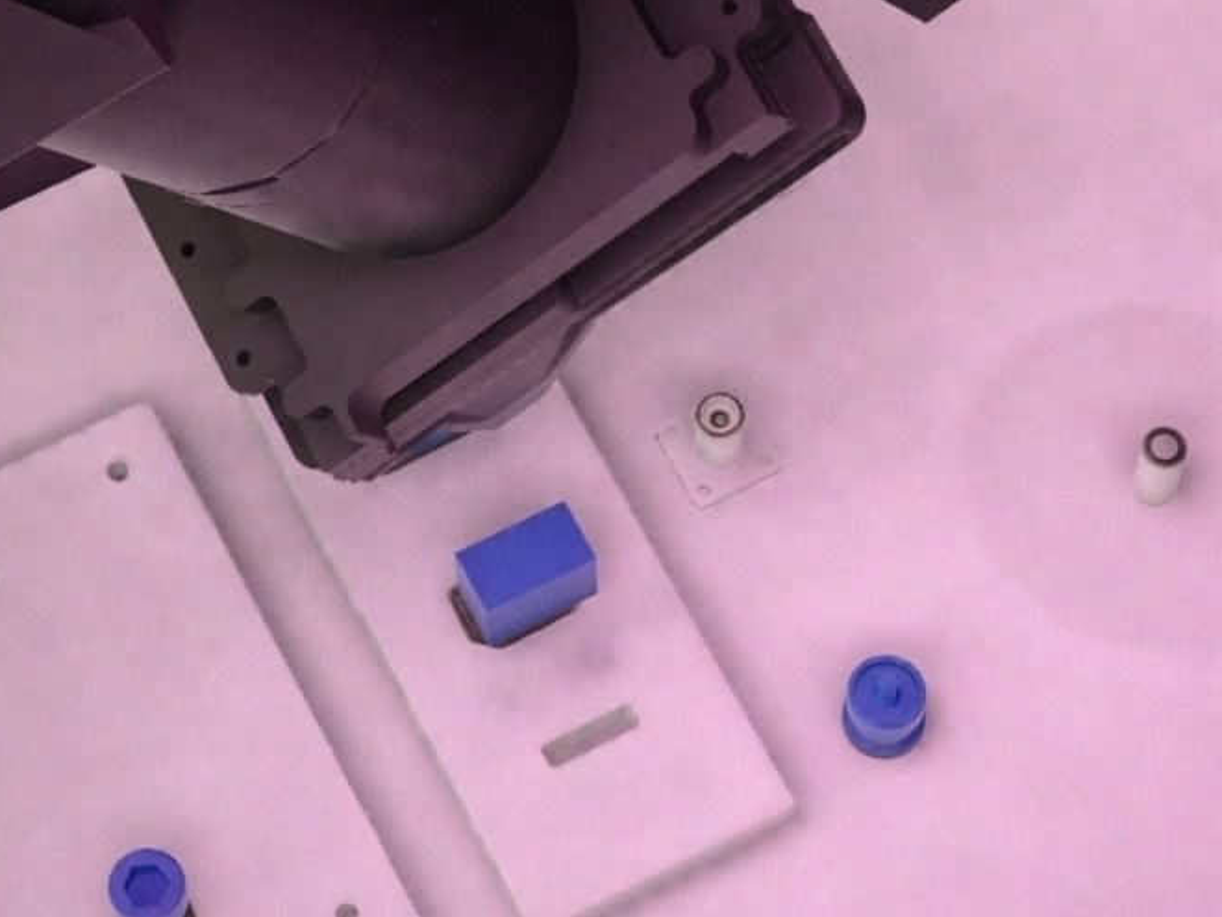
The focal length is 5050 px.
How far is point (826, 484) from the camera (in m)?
0.888
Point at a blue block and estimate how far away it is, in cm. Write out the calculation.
Pixel: (521, 590)
Edge pixels: (466, 602), (588, 543)
Size in pixels = sqrt((588 - 466)^2 + (602 - 543)^2) = 136 px
True size: about 2.4 cm
Depth = focal length * true size / size in pixels = 5050 * 2.4 / 136 = 89.1 cm
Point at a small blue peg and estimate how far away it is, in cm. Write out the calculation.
Pixel: (154, 880)
Edge pixels: (109, 896), (188, 896)
Size in pixels = 188 - 109 = 79 px
True size: about 1.3 cm
Depth = focal length * true size / size in pixels = 5050 * 1.3 / 79 = 83.1 cm
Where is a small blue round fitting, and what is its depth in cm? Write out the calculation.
Pixel: (880, 680)
Edge pixels: (842, 707), (925, 707)
Size in pixels = 925 - 842 = 83 px
True size: about 1.5 cm
Depth = focal length * true size / size in pixels = 5050 * 1.5 / 83 = 91.3 cm
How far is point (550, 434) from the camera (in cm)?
88.4
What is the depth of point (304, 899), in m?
0.851
